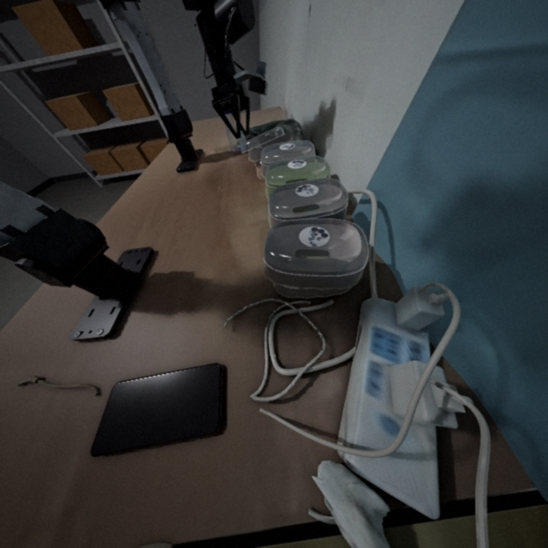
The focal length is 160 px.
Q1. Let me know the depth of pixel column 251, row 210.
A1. Along the camera's viewing axis, pixel column 251, row 210 is 0.434 m out.

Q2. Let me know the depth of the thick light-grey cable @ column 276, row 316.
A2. Along the camera's viewing axis, the thick light-grey cable @ column 276, row 316 is 0.250 m out.

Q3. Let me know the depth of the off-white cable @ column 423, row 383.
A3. Along the camera's viewing axis, the off-white cable @ column 423, row 383 is 0.095 m out.

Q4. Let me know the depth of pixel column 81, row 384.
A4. Along the camera's viewing axis, pixel column 81, row 384 is 0.228 m out.

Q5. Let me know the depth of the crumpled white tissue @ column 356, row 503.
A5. Along the camera's viewing axis, the crumpled white tissue @ column 356, row 503 is 0.127 m out.

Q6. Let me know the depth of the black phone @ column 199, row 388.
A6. Along the camera's viewing axis, the black phone @ column 199, row 388 is 0.206 m out.

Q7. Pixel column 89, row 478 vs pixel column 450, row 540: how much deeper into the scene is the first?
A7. The depth of pixel column 89, row 478 exceeds that of pixel column 450, row 540 by 0.043 m.

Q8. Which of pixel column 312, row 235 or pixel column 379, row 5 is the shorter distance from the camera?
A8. Of pixel column 312, row 235 and pixel column 379, row 5, the lower depth value goes to pixel column 312, row 235.

